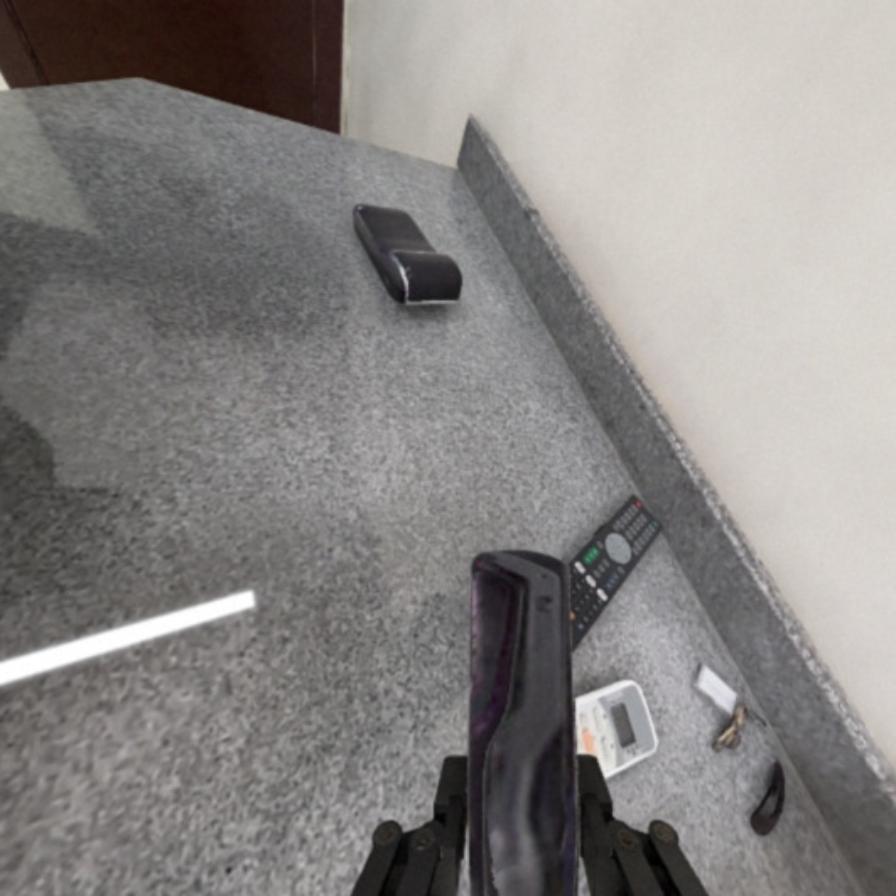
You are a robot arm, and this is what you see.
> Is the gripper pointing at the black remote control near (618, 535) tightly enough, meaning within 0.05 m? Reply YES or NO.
NO
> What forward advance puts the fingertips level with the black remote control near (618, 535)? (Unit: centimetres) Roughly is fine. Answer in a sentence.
The approach-axis offset between the TCP and the black remote control near (618, 535) is 24 cm.
